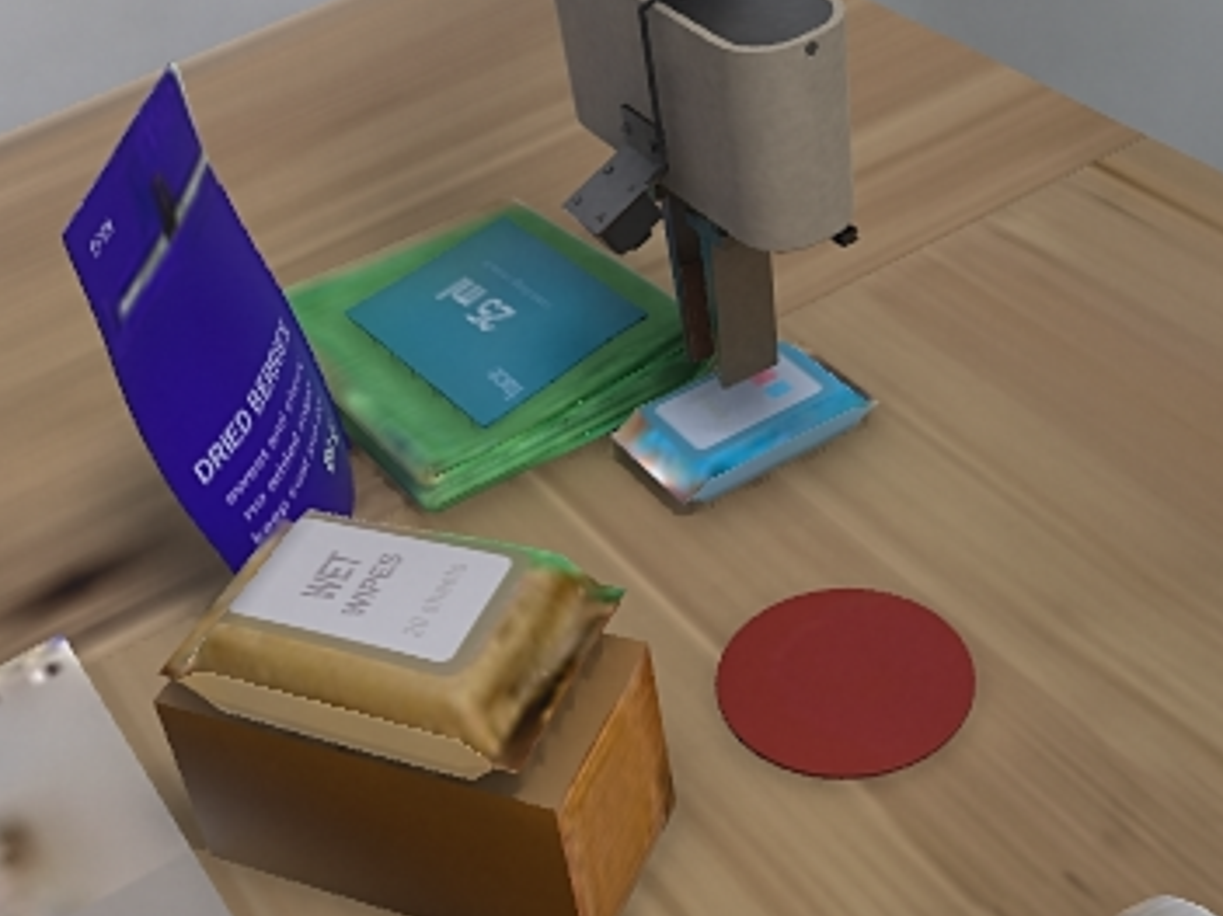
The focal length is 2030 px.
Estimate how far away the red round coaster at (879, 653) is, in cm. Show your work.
True size ≈ 9.2 cm
Edge pixels: (715, 684), (974, 684)
Apparent size = 974 − 715 = 259 px
Depth = focal length × true size ÷ apparent size = 2030 × 9.2 ÷ 259 = 72.1 cm
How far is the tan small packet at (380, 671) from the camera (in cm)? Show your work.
True size ≈ 7.6 cm
Edge pixels: (358, 748), (421, 530)
Apparent size = √((421 − 358)² + (748 − 530)²) = 227 px
Depth = focal length × true size ÷ apparent size = 2030 × 7.6 ÷ 227 = 68.0 cm
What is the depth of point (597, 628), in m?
0.639
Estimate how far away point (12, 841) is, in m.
0.740
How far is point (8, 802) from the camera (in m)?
0.756
